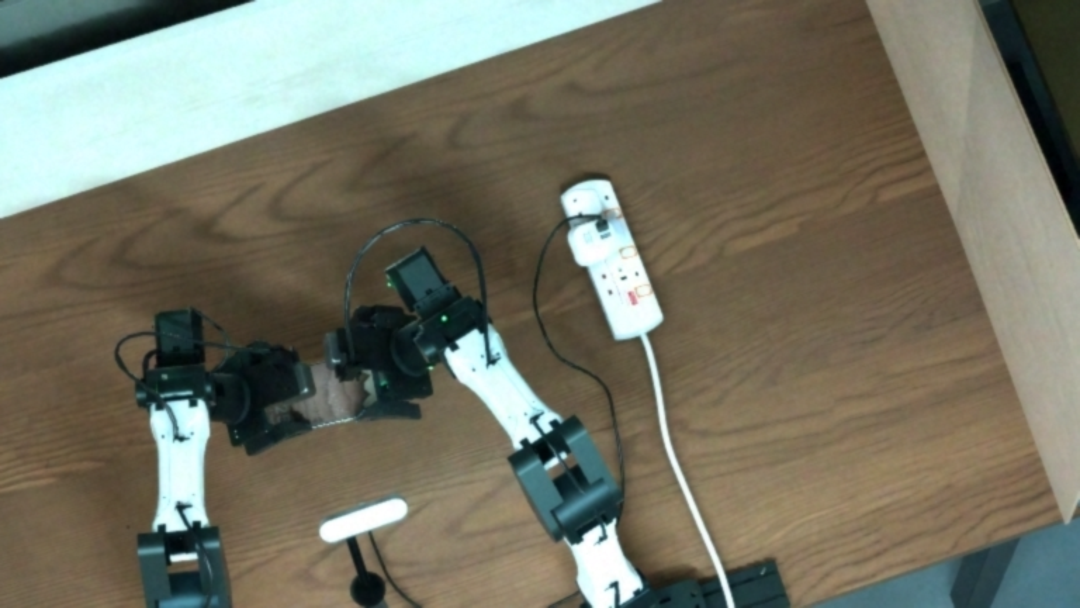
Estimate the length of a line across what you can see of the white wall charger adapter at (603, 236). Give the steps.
True size ≈ 6.9 cm
Opposite edges: (571, 250), (622, 229)
Size in pixels = √((622 − 571)² + (250 − 229)²) = 55 px
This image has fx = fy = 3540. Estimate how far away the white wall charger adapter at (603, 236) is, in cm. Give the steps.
Distance = focal length × true size / size in pixels = 3540 × 6.9 / 55 = 444.1 cm
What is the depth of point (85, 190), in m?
4.514
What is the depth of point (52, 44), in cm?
429.8
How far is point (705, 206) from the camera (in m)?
4.479
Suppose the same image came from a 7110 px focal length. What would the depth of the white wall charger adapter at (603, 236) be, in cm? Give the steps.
Distance = focal length × true size / size in pixels = 7110 × 6.9 / 55 = 892.0 cm
